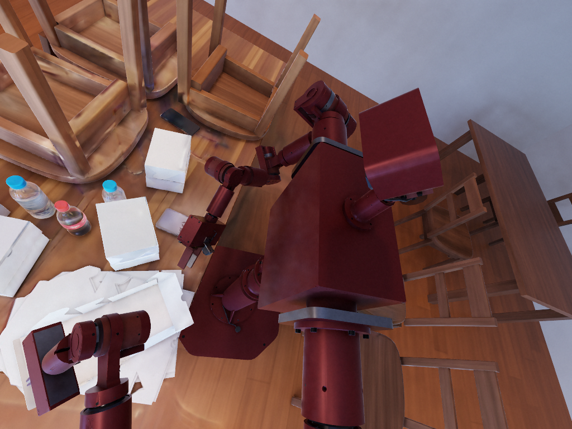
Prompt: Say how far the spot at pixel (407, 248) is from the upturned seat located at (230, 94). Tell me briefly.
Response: Somewhere around 184.4 centimeters.

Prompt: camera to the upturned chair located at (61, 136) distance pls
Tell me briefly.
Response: That's 60.4 centimeters.

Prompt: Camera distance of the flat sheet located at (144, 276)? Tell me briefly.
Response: Roughly 74.8 centimeters from the viewpoint.

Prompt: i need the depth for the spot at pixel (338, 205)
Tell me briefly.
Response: Looks like 42.2 centimeters.

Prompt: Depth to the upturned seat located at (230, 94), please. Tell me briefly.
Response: Its depth is about 119.4 centimeters.

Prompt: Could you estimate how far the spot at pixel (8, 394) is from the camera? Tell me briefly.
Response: 102.6 centimeters, roughly.

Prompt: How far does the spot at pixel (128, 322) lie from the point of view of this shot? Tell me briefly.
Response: 41.6 centimeters.

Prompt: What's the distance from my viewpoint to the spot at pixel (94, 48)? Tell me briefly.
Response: I'd estimate 91.4 centimeters.

